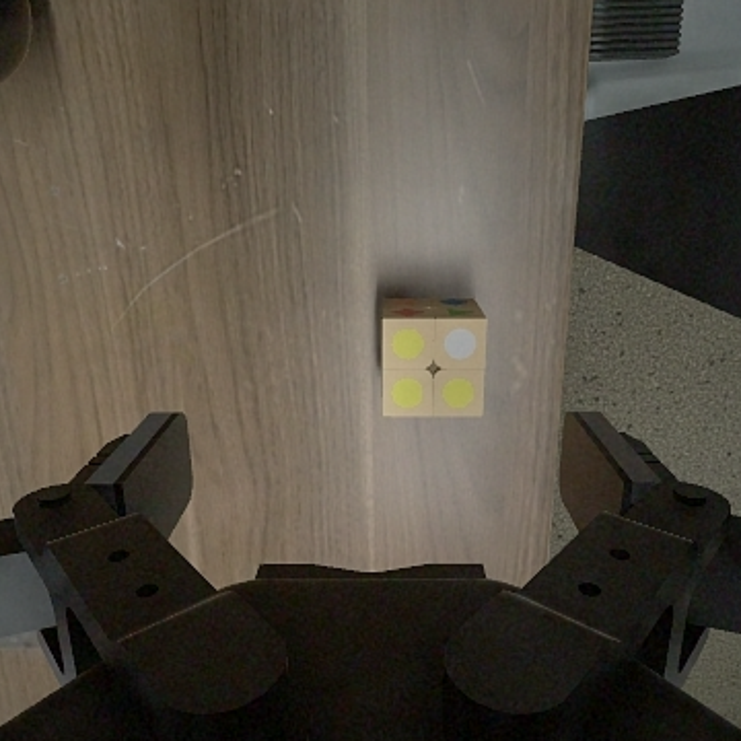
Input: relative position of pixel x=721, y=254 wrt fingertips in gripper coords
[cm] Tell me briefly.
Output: About 22.6 centimeters right, 0.5 centimeters up and 29.1 centimeters forward.
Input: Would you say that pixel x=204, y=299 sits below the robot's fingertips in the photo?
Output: No.
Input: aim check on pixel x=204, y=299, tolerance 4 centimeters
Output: no
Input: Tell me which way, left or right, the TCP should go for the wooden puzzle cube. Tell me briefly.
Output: Hmm, right.
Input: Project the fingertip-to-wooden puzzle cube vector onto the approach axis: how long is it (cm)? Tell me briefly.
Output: Around 15.3 centimeters forward.
